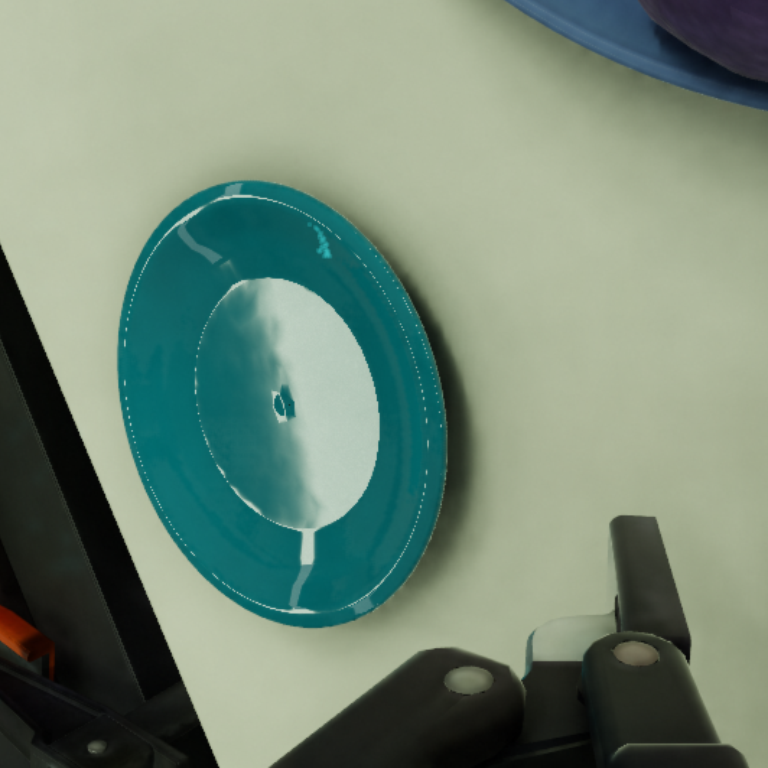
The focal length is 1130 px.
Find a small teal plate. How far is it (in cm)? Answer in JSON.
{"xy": [334, 441], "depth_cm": 24.5}
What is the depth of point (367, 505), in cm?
24.2
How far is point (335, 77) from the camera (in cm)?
23.1
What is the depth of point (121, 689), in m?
0.40
